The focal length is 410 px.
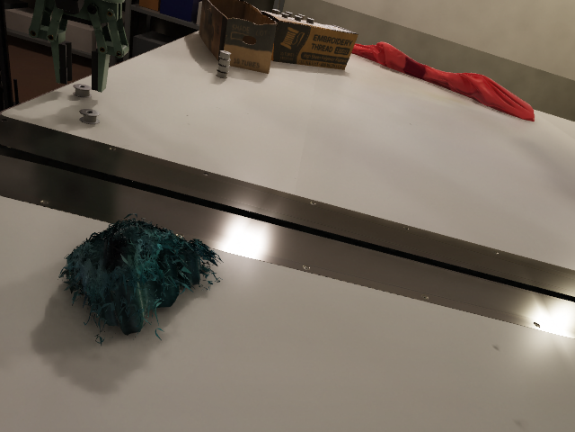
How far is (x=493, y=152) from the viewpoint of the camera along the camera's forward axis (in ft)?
2.876

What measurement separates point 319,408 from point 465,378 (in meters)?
0.126

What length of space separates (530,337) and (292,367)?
0.238 meters

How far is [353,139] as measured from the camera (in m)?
0.709

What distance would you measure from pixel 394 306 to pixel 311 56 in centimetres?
92.2

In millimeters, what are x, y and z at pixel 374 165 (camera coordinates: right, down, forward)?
(135, -79, 634)

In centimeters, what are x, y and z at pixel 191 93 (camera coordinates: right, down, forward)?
(-15.9, -20.5, 70.0)

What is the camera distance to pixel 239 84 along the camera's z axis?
816 millimetres

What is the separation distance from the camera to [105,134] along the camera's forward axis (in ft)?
1.635

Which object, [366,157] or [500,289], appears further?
[366,157]

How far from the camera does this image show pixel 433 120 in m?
0.984

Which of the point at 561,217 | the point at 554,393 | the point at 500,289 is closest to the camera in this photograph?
the point at 554,393

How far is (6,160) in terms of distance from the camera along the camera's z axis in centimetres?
40.4

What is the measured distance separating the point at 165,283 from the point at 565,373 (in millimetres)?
335

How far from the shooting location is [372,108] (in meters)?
0.926

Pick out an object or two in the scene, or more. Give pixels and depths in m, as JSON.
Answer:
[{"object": "red cloth", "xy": [404, 63], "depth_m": 1.429}]

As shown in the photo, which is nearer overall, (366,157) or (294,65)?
(366,157)

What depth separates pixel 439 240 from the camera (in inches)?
18.93
